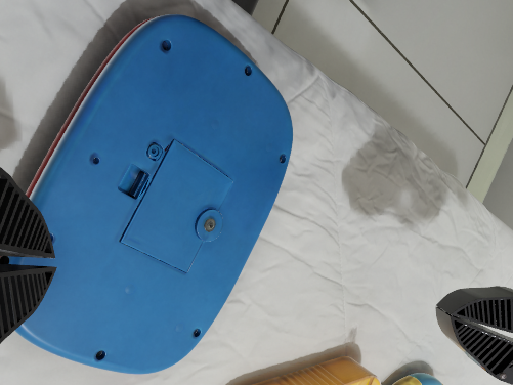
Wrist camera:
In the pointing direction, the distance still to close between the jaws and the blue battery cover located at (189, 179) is 7.2 cm.
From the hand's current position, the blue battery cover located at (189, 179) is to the right.
